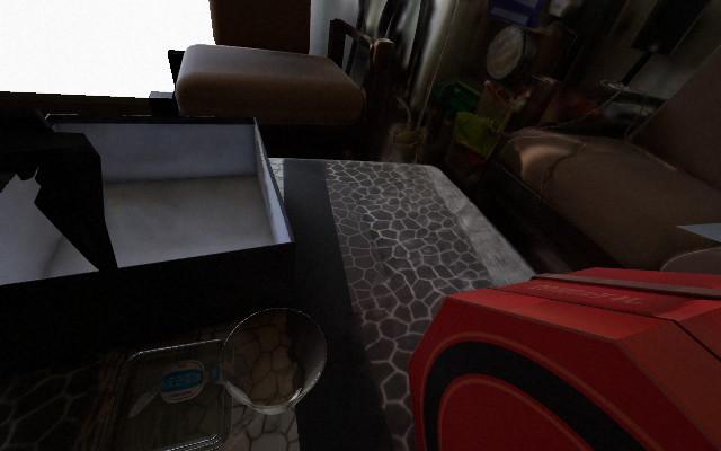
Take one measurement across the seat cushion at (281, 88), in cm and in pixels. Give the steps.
True size ≈ 56.9 cm
Endpoints: (178, 77), (365, 97)
Size in pixels = √((365 − 178)² + (97 − 77)²) = 188 px
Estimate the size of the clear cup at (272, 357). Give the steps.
True size ≈ 9.1 cm
Endpoints: (238, 323), (307, 392)
Size in pixels = √((307 − 238)² + (392 − 323)²) = 98 px
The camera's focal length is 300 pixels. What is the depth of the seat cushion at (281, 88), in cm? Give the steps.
Depth = focal length × true size / size in pixels = 300 × 56.9 / 188 = 90.8 cm
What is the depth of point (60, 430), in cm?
25.9
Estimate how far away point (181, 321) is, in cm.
32.7
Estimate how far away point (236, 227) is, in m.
0.478
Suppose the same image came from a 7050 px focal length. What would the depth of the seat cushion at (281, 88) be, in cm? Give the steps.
Depth = focal length × true size / size in pixels = 7050 × 56.9 / 188 = 2133.8 cm
